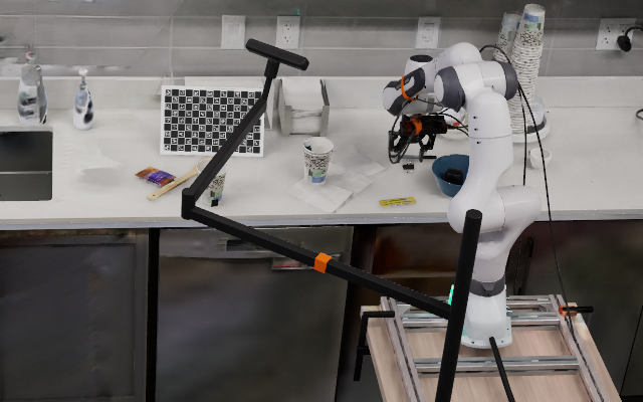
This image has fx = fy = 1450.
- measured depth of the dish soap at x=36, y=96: 14ft
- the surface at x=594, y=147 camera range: 15ft
